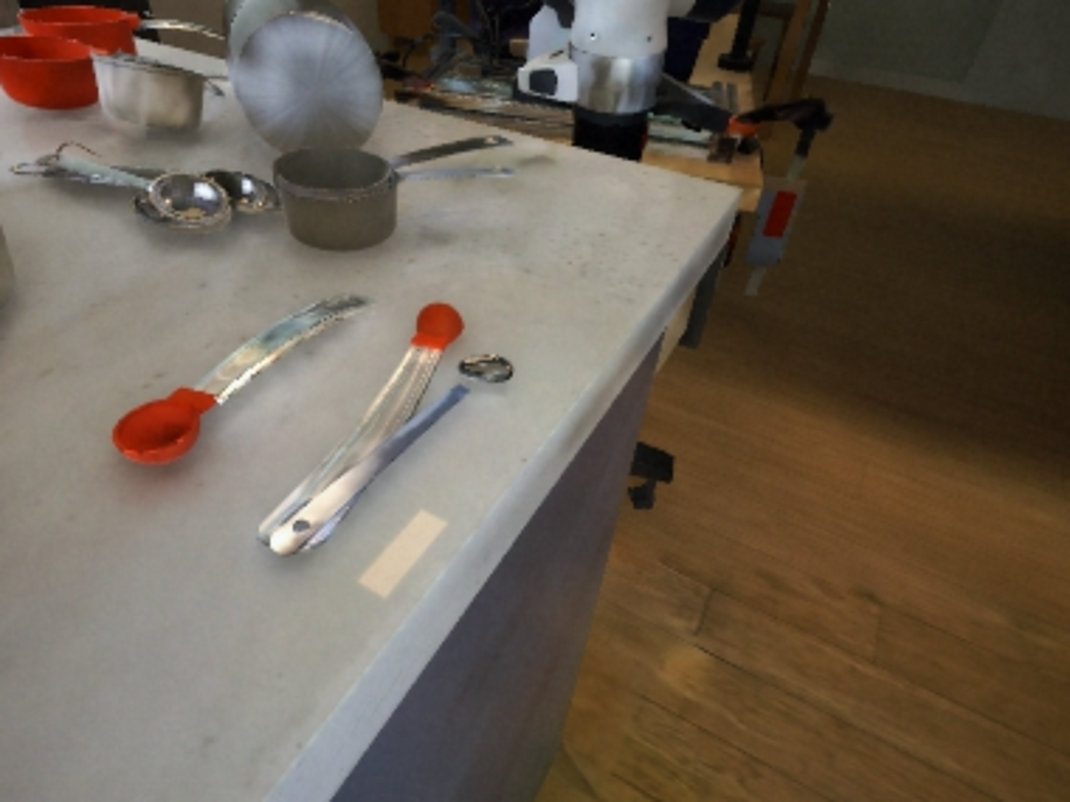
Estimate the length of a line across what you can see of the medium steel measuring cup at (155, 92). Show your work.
Real size ≈ 3.5 cm
Edge pixels: (150, 126), (160, 65)
Apparent size = √((160 − 150)² + (126 − 65)²) = 62 px
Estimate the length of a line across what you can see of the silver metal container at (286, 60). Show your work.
Real size ≈ 7.6 cm
Edge pixels: (228, 65), (371, 54)
Apparent size = √((371 − 228)² + (65 − 54)²) = 143 px
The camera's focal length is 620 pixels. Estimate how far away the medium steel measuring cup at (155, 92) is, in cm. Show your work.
Depth = focal length × real size ÷ apparent size = 620 × 3.5 ÷ 62 = 35.0 cm
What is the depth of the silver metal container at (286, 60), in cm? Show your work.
Depth = focal length × real size ÷ apparent size = 620 × 7.6 ÷ 143 = 33.0 cm
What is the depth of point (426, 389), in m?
0.231
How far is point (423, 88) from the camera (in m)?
0.962
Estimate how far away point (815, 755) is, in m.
1.007
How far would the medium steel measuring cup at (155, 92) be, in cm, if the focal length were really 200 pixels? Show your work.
Depth = focal length × real size ÷ apparent size = 200 × 3.5 ÷ 62 = 11.3 cm
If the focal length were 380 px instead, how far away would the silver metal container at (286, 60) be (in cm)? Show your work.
Depth = focal length × real size ÷ apparent size = 380 × 7.6 ÷ 143 = 20.2 cm
